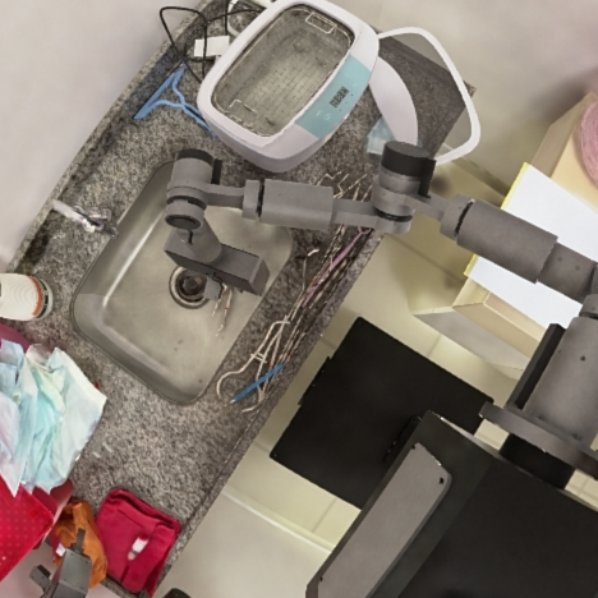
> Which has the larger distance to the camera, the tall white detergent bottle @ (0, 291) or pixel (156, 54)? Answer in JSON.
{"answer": "pixel (156, 54)"}
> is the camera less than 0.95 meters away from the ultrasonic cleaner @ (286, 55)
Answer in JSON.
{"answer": true}
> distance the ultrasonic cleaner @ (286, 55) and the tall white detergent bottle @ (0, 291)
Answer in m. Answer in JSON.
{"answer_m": 0.598}
